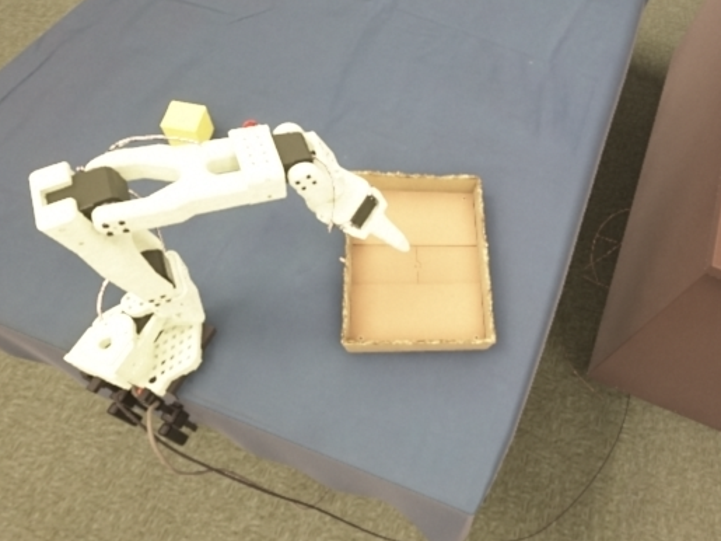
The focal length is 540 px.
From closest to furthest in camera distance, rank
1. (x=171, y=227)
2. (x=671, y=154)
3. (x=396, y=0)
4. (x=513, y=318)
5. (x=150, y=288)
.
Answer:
(x=150, y=288) < (x=513, y=318) < (x=171, y=227) < (x=396, y=0) < (x=671, y=154)

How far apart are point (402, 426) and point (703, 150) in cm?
89.0

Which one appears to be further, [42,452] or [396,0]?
[42,452]

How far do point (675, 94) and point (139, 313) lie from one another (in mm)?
1575

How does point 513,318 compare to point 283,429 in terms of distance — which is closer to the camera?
point 283,429

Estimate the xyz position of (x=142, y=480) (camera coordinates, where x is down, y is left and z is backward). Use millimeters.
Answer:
(445, 443, -1295)

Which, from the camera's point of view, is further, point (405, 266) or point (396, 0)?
point (396, 0)

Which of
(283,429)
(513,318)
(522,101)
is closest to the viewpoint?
(283,429)

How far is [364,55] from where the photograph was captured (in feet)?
2.777

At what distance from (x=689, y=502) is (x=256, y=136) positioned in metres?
1.316

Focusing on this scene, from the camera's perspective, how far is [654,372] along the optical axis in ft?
3.626

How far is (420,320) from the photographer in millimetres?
639

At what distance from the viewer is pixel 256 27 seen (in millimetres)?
873

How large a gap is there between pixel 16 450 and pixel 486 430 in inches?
45.15

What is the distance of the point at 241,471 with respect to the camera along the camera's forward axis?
1.289m

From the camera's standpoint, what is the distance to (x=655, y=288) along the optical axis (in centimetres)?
98.8

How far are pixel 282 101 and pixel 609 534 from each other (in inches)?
45.04

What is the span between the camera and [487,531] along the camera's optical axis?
3.909 feet

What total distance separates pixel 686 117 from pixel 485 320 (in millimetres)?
1028

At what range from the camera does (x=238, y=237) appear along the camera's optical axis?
70.6cm

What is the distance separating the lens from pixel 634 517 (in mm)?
1178

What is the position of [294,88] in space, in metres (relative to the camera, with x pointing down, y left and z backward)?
(-0.259, 0.084, -0.816)

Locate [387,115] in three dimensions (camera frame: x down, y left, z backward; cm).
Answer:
(-22.3, -4.5, -79.2)
